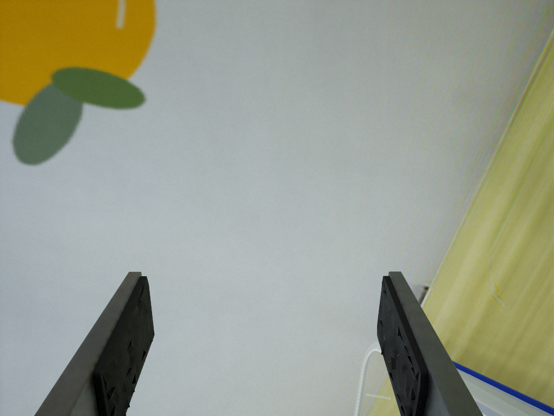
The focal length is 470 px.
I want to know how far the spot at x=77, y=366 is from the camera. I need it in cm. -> 11.2 cm
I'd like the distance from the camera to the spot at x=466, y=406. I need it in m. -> 0.101 m
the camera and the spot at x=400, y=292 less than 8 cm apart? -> Nope
